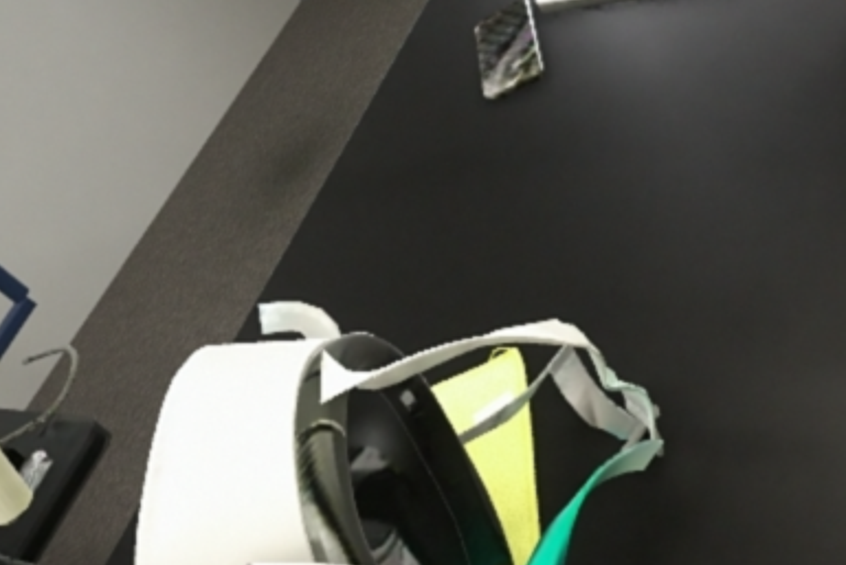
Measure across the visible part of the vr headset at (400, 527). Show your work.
Real size ≈ 20.2 cm
Opposite edges: (140, 509), (569, 539)
Size in the image = √((569 - 140)² + (539 - 509)²) = 430 px
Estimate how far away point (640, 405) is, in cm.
51.7
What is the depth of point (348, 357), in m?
0.472
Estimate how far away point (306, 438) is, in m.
0.430
